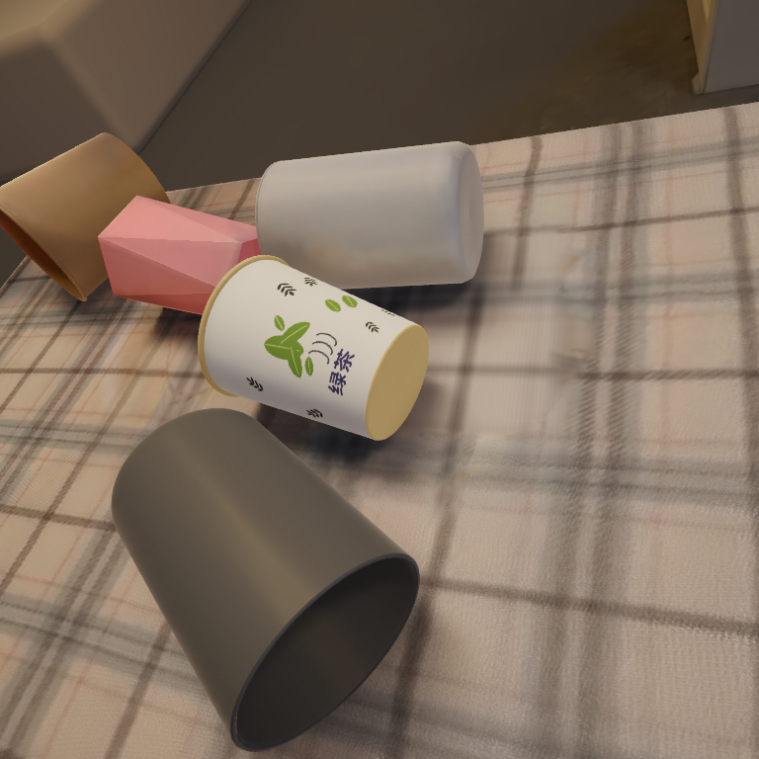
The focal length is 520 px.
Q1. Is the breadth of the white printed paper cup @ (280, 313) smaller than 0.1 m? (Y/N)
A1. Y

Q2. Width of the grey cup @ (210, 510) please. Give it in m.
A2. 0.07 m

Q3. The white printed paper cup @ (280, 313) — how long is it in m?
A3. 0.10 m

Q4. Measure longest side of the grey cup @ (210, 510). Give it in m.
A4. 0.12 m

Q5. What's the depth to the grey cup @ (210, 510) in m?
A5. 0.16 m

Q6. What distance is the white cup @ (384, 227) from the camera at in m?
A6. 0.24 m

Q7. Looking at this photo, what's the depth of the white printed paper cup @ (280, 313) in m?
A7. 0.22 m

